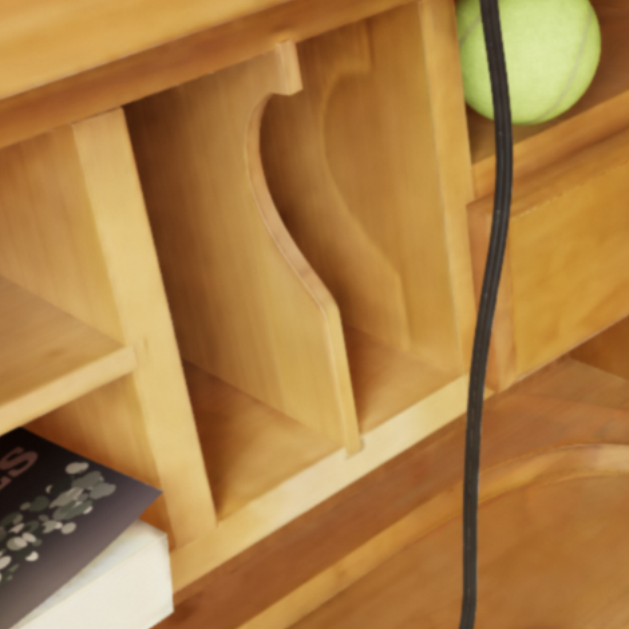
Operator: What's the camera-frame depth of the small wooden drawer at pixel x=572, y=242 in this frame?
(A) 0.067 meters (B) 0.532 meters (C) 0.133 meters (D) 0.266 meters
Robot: (B) 0.532 meters
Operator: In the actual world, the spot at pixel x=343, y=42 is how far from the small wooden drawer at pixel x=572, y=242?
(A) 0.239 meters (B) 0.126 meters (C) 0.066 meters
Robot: (B) 0.126 meters
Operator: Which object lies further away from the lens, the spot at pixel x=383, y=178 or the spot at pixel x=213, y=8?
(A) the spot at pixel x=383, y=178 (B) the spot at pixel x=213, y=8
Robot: (A) the spot at pixel x=383, y=178
